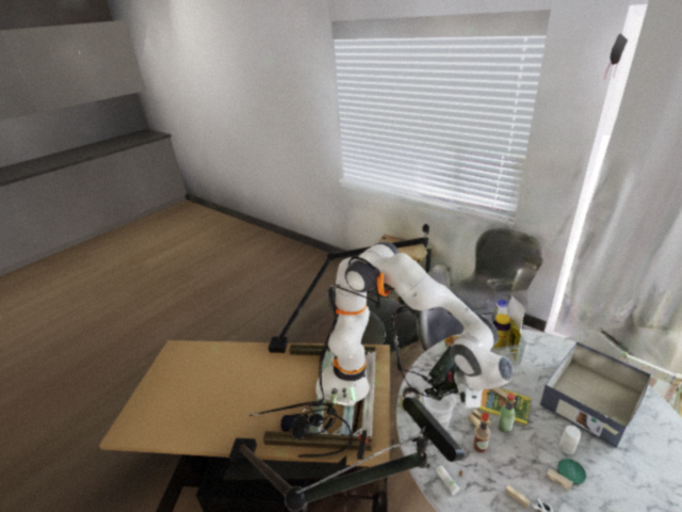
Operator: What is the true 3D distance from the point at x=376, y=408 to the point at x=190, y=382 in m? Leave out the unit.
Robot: 0.86
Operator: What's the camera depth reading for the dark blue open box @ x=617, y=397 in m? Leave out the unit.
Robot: 1.60
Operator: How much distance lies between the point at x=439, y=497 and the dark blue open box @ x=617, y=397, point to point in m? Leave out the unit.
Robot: 0.84
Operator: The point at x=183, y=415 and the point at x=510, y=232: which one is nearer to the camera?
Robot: point at x=183, y=415
